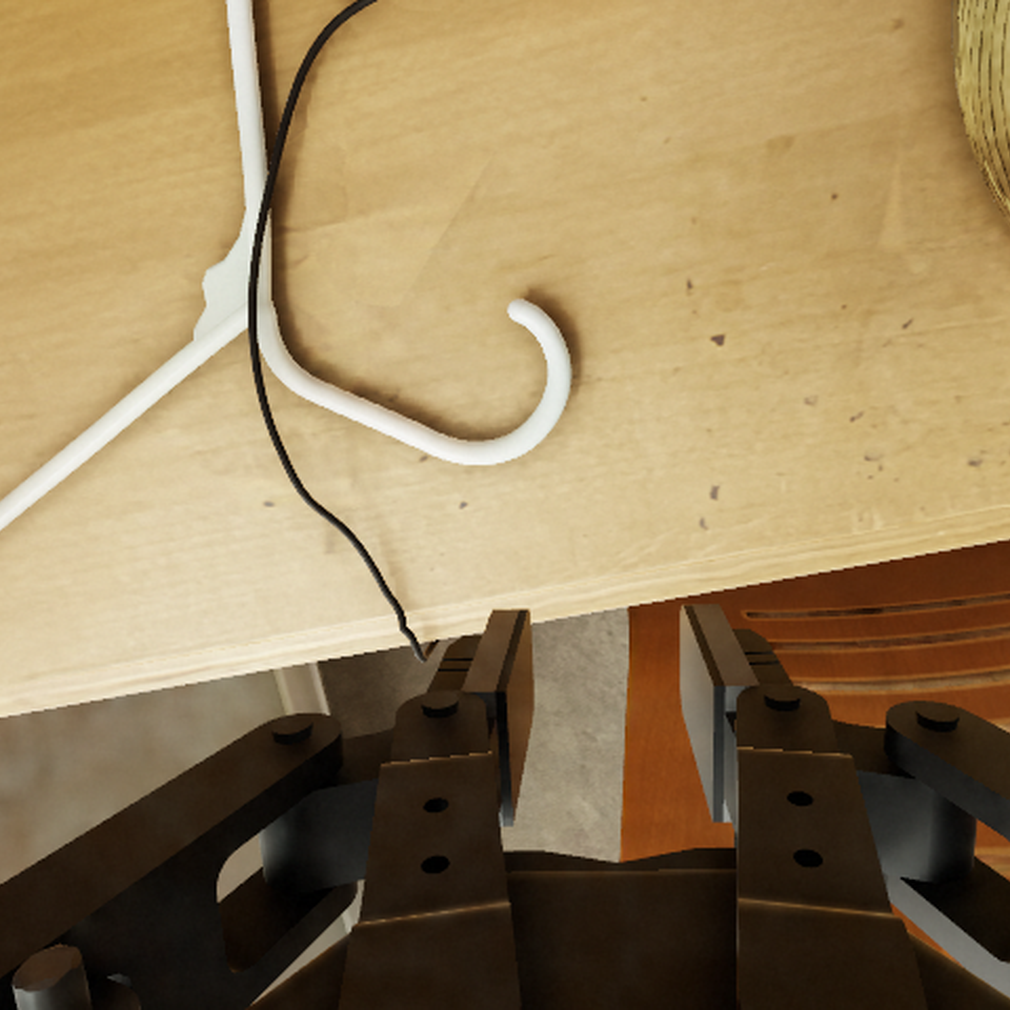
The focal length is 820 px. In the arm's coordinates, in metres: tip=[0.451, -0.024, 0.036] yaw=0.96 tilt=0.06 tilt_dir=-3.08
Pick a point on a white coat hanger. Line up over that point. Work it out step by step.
White coat hanger: pixel (224, 310)
Spot straight below the gripper: (613, 520)
Gap right in the picture ≈ -0.126 m
Gap up in the picture ≈ 0.073 m
Picture right, in the arm's axes = (cos(yaw), sin(yaw)) = (cos(0.96), sin(0.96)) = (0.574, 0.819)
Picture up, in the arm's axes = (-sin(yaw), cos(yaw)) = (-0.819, 0.574)
Move = gap right · picture right + gap up · picture up = -0.126 · (0.574, 0.819) + 0.073 · (-0.819, 0.574) = (-0.132, -0.061) m
Goal = tip + move = (0.451, -0.024) + (-0.132, -0.061) = (0.319, -0.085) m
Distance to move = √((-0.132)² + (-0.061)²) = 0.145 m
Already lined up (within 0.02 m)? 0.145 ≥ 0.02, so no
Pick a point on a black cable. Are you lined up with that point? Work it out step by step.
Black cable: pixel (268, 421)
Spot straight below the gripper: (613, 520)
Gap right in the picture ≈ -0.110 m
Gap up in the picture ≈ 0.037 m
Picture right, in the arm's axes = (cos(yaw), sin(yaw)) = (cos(0.96), sin(0.96)) = (0.574, 0.819)
Picture up, in the arm's axes = (-sin(yaw), cos(yaw)) = (-0.819, 0.574)
Move = gap right · picture right + gap up · picture up = -0.110 · (0.574, 0.819) + 0.037 · (-0.819, 0.574) = (-0.093, -0.069) m
Goal = tip + move = (0.451, -0.024) + (-0.093, -0.069) = (0.358, -0.093) m
Distance to move = √((-0.093)² + (-0.069)²) = 0.116 m
Lined up (within 0.02 m)? 0.116 ≥ 0.02, so no
